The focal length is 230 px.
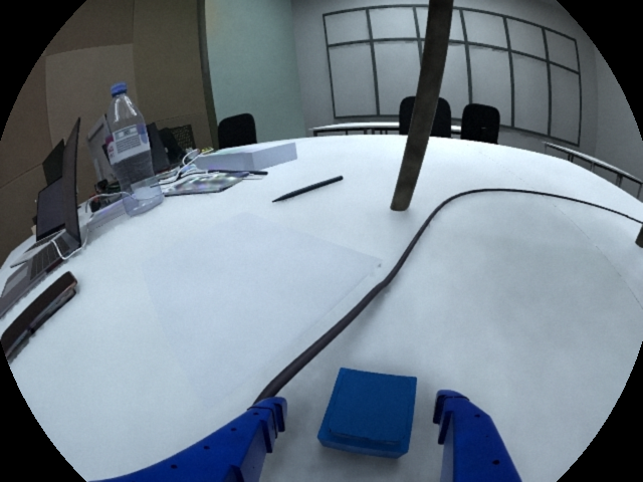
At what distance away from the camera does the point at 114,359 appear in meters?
0.100

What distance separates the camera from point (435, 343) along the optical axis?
106 millimetres

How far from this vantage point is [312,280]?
16.6 cm

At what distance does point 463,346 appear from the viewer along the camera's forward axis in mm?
100

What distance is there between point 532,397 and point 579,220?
1.095 ft

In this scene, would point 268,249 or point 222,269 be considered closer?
point 222,269

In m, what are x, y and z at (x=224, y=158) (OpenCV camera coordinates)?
(-0.295, -0.252, 0.632)

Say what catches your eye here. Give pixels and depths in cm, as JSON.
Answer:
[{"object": "black cable", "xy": [307, 355], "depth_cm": 7.9}, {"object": "blue block", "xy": [374, 414], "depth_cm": 6.2}, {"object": "phone", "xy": [69, 281], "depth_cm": 16.1}, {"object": "pen", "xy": [297, 192], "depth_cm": 33.6}, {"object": "water bottle", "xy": [123, 126], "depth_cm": 29.7}]

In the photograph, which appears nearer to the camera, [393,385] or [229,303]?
[393,385]

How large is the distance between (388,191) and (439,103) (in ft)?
5.508

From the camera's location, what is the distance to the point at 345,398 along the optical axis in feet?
0.225

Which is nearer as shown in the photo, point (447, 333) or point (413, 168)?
point (447, 333)

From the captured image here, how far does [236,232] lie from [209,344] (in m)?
0.153

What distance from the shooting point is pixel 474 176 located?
380 millimetres

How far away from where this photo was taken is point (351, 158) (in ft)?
1.893

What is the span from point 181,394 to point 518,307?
0.693 feet

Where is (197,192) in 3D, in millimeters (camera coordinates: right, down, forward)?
(-265, -104, 440)

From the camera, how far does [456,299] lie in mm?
131
